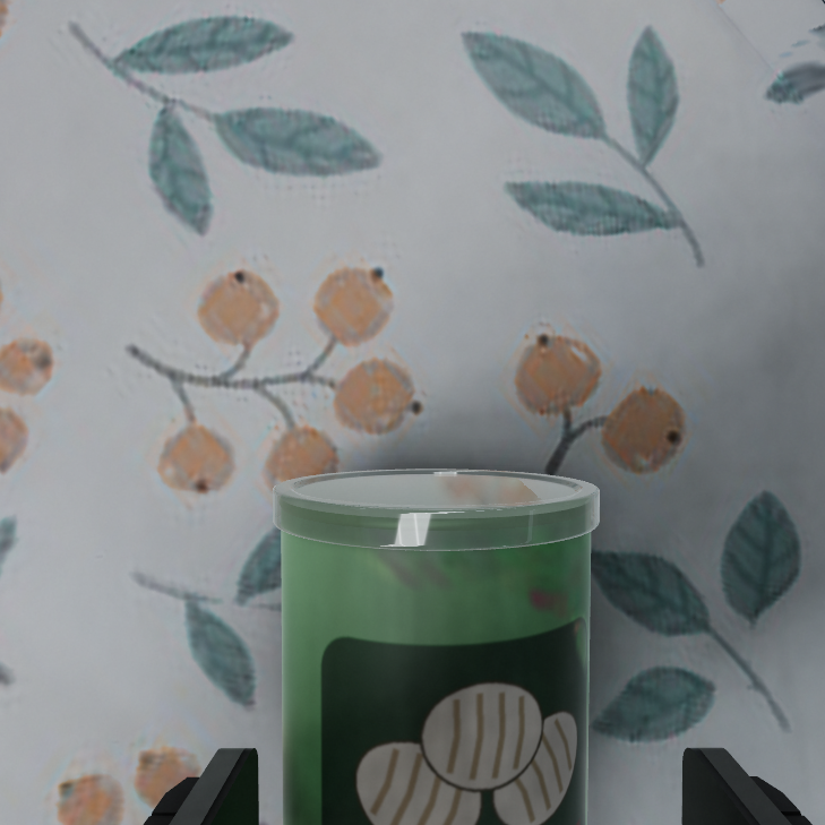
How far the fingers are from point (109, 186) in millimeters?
175

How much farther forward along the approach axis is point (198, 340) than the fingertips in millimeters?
44

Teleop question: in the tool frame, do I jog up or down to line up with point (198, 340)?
up

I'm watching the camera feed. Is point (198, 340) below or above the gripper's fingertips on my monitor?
above

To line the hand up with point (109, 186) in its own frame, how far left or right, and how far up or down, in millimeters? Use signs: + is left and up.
+97, +139

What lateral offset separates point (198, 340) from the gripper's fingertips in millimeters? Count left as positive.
+73

